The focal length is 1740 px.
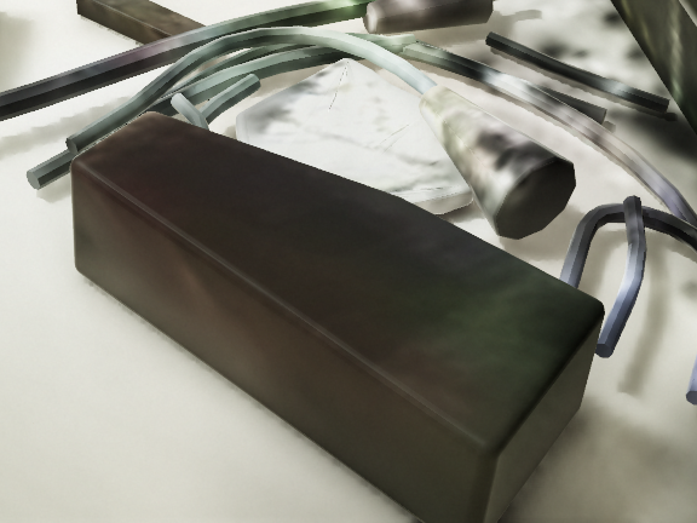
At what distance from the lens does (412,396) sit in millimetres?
446

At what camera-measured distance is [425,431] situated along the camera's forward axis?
448 millimetres

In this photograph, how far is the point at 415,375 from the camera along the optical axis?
451 millimetres

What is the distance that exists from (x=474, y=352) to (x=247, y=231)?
7.4cm

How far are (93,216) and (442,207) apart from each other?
0.116 metres

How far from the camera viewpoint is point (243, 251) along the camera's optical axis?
1.568 feet

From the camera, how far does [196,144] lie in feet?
1.664

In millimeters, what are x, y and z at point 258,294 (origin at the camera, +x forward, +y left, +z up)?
(469, 24, -9)

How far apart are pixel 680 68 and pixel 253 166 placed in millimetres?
179

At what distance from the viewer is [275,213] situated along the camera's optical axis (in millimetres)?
489

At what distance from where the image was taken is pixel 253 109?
1.888ft

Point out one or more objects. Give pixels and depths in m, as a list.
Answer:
- dark rectangular box (324, 303): 0.466 m

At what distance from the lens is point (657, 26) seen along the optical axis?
615 millimetres

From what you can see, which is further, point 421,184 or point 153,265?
point 421,184

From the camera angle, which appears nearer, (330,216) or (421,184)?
(330,216)

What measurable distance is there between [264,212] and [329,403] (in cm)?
5.8

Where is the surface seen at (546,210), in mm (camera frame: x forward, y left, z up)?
(553, -63, 16)

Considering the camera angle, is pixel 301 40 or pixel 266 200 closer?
pixel 266 200
